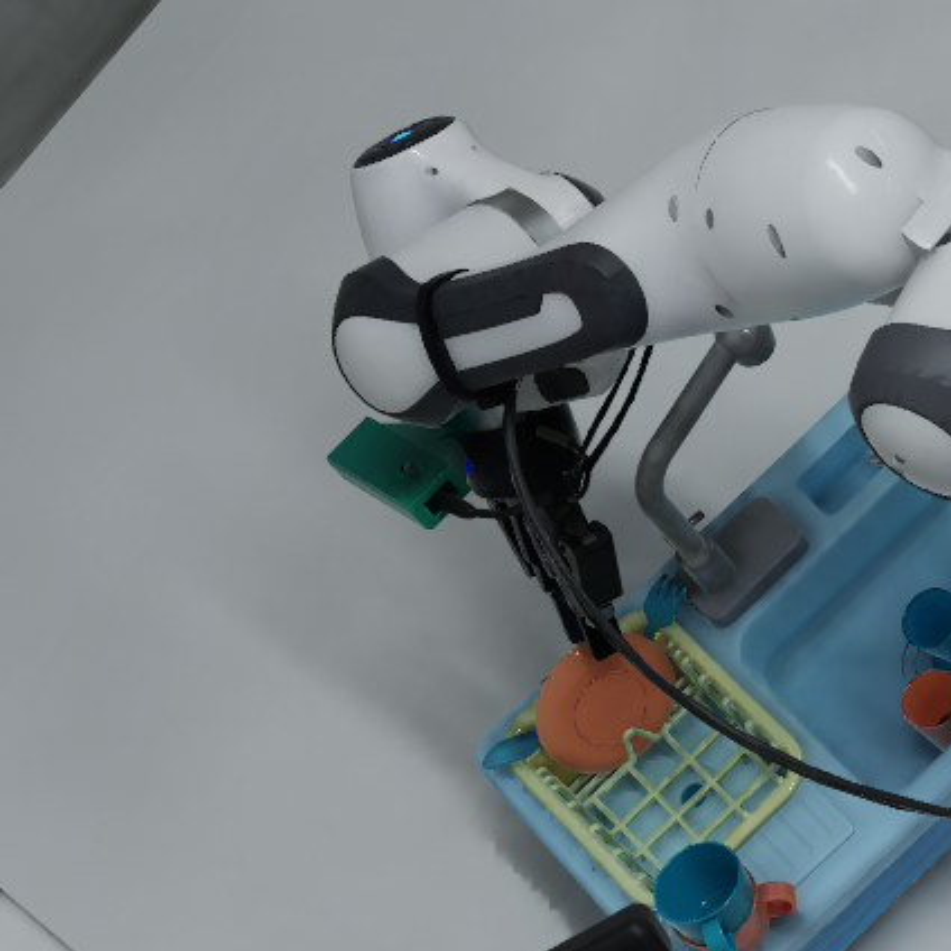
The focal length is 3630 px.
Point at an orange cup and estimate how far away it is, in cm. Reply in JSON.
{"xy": [772, 893], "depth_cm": 217.0}
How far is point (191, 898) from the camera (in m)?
2.502
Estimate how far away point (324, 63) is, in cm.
280.4
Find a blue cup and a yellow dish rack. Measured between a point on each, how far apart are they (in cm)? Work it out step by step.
Blue cup: pixel (712, 889), depth ~ 220.4 cm
Yellow dish rack: pixel (534, 772), depth ~ 231.4 cm
Difference across the image ~ 13.0 cm
Depth difference = 231.4 - 220.4 = 11.0 cm
Distance = sqrt(difference across the image**2 + depth difference**2) = sqrt(13.0**2 + 11.0**2) = 17.0 cm
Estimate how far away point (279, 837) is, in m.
2.497
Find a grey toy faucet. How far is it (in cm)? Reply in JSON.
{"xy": [727, 586], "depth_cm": 231.1}
